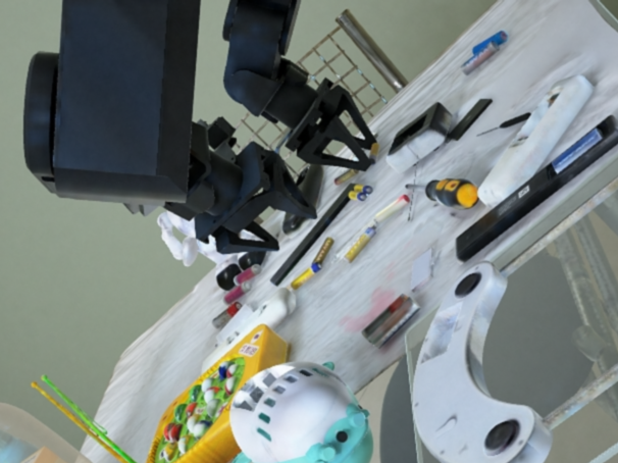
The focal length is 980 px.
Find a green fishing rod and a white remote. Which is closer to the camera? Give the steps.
Green fishing rod: at (98, 431), depth: about 92.8 cm
White remote: at (539, 129), depth: about 82.5 cm
Depths: 82.5 < 92.8
Answer: white remote
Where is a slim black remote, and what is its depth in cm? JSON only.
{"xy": [547, 178], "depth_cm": 77.1}
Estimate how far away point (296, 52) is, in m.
2.869
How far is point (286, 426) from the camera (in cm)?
66.2
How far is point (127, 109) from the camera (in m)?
0.610
